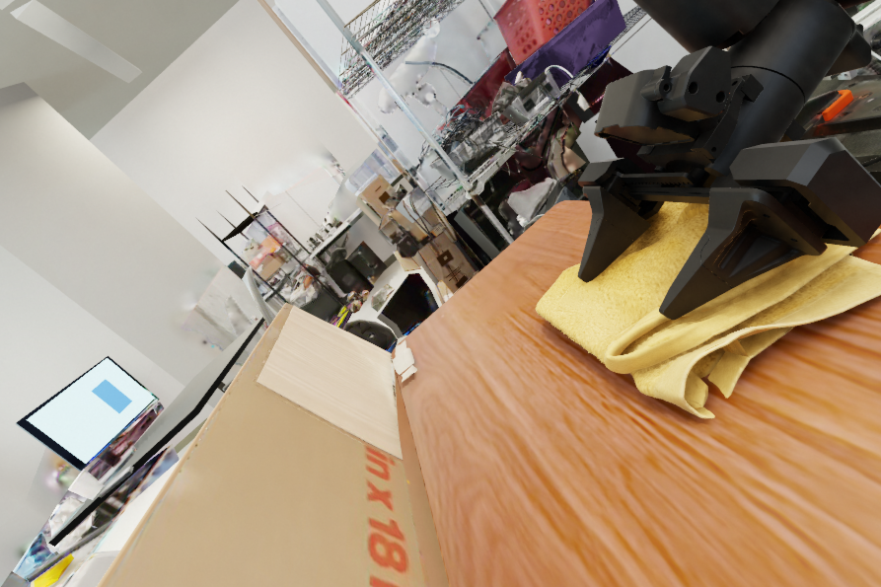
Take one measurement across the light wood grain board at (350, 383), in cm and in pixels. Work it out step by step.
Actual size: about 14.9 cm
Edge pixels: (274, 345), (396, 406)
Size in the image = sqrt((396 - 274)^2 + (406 - 345)^2) = 136 px
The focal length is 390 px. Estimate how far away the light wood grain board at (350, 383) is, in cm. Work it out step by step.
Distance from the camera = focal length * actual size / size in the image = 390 * 14.9 / 136 = 42.7 cm
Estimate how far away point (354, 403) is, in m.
0.393
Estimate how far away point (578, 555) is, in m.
0.195
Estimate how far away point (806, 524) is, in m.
0.151
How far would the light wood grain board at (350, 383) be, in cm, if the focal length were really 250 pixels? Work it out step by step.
Distance from the camera = focal length * actual size / size in the image = 250 * 14.9 / 136 = 27.4 cm
